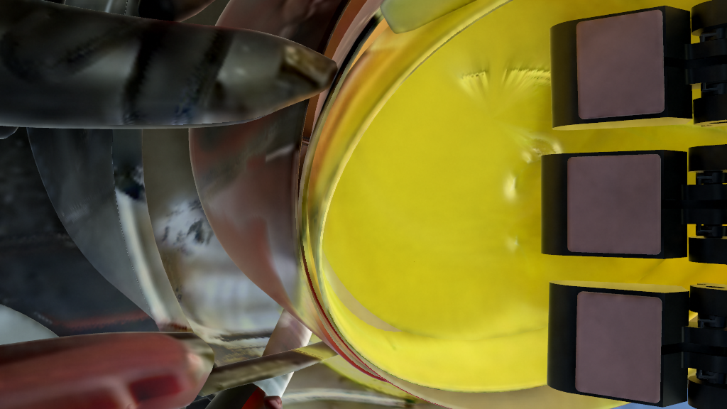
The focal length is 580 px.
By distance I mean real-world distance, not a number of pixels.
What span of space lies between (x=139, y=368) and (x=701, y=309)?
0.127m

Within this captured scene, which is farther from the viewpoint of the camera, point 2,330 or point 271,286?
point 2,330

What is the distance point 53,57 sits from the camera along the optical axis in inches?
3.89

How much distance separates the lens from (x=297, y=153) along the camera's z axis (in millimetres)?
153

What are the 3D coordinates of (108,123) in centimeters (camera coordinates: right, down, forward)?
(-4.8, -1.5, 11.0)

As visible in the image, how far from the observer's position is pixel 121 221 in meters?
0.137

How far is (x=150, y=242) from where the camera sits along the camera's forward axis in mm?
144

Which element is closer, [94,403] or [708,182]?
[94,403]

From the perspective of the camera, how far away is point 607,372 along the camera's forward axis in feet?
0.441

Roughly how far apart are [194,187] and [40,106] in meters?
0.182

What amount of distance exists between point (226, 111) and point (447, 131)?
0.118 metres

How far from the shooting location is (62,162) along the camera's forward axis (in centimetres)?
18.9

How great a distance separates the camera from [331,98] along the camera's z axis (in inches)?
5.61

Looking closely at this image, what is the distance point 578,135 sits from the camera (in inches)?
9.41

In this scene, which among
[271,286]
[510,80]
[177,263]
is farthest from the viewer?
[177,263]

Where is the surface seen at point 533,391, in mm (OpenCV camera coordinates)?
(65, 72, 223)

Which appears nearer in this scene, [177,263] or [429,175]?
[429,175]

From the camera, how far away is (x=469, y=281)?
25.0 cm

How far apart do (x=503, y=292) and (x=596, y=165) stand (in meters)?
0.117

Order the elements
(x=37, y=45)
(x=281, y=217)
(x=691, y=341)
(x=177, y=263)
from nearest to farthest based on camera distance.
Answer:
(x=37, y=45), (x=691, y=341), (x=281, y=217), (x=177, y=263)

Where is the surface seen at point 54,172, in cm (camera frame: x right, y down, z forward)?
(-10.7, -1.1, 20.1)

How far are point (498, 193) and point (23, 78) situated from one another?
192 millimetres

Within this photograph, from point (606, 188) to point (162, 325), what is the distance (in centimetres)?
11.6
